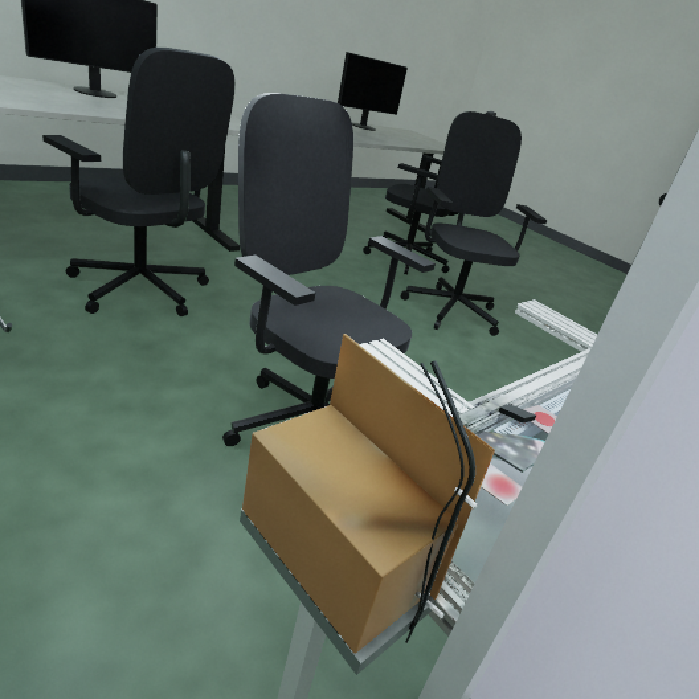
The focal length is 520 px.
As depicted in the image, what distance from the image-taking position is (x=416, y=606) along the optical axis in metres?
0.59

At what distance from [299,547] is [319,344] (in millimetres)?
1057

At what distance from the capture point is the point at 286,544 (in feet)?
1.96

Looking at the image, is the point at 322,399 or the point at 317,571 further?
the point at 322,399

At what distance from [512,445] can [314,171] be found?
47.06 inches

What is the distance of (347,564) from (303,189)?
1412 millimetres

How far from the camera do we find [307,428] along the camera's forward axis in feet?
2.07

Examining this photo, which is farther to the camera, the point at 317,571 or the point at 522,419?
the point at 522,419

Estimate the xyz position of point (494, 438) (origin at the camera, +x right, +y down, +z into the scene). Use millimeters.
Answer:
(250, 155, 881)

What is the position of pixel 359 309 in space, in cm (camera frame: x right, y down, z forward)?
(3.6, -14.6, 187.2)

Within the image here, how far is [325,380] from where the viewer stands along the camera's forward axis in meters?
1.86

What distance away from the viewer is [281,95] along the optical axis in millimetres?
1527

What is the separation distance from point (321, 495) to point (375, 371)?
0.15 meters

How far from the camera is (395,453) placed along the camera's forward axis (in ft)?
1.98

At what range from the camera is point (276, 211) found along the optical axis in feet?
5.44

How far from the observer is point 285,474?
0.57m

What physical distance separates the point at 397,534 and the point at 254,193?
1288 mm

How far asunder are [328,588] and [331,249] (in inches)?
58.57

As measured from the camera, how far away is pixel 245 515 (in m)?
0.67

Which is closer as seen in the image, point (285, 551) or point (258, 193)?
point (285, 551)

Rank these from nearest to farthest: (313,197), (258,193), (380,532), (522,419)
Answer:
(380,532) < (522,419) < (258,193) < (313,197)

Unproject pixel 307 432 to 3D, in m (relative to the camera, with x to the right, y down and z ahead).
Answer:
(-0.049, 0.098, 0.624)

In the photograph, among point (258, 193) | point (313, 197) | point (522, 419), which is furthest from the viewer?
point (313, 197)
